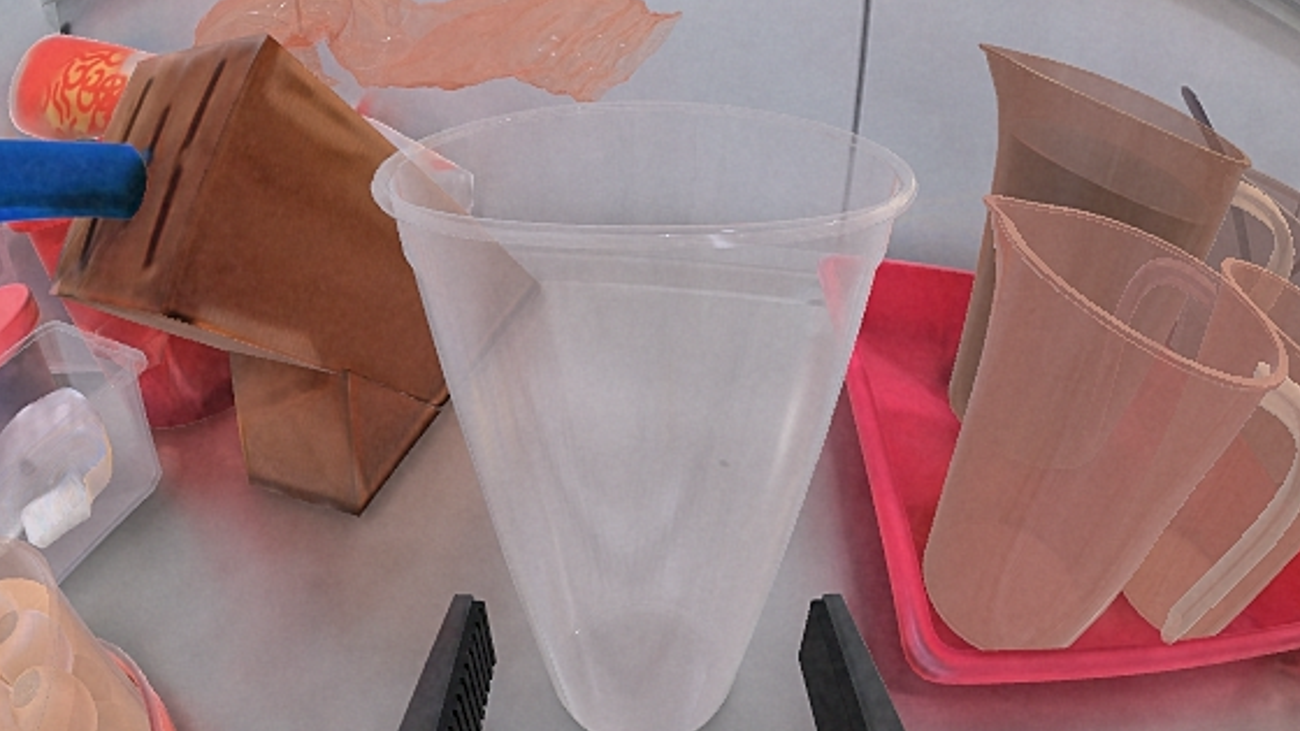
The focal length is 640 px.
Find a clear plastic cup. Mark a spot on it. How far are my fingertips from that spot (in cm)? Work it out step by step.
Where the fingertips would meet: pixel (647, 596), depth ≈ 15.7 cm
Clear plastic cup: pixel (653, 416), depth ≈ 8.4 cm
Ahead = object depth − fingertip depth = 8.4 − 15.7 = -7.3 cm
Right of the fingertips ≈ -0.1 cm
Down from the fingertips ≈ -4.2 cm
Distance = √(ahead² + right² + down²) = √((-7.3)² + (-0.1)² + (-4.2)²) = 8.4 cm
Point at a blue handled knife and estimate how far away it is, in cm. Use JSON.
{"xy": [94, 170], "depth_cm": 12.5}
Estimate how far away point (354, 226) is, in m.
0.21
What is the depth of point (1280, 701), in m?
0.15
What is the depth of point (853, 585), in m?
0.22
